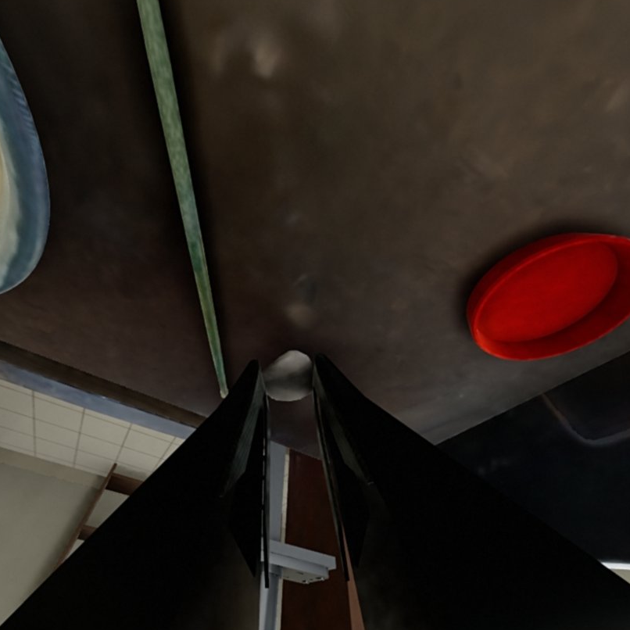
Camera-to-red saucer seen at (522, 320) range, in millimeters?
116 millimetres.
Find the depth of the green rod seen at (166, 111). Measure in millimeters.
64 millimetres.
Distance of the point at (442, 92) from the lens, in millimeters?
73 millimetres.
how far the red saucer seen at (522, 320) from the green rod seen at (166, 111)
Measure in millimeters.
144 millimetres.
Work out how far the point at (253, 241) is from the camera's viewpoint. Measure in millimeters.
92 millimetres.
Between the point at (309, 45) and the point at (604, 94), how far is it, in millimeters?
76 millimetres.
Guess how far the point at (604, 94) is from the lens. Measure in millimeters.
77 millimetres.
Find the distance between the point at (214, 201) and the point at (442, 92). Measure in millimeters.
71 millimetres.
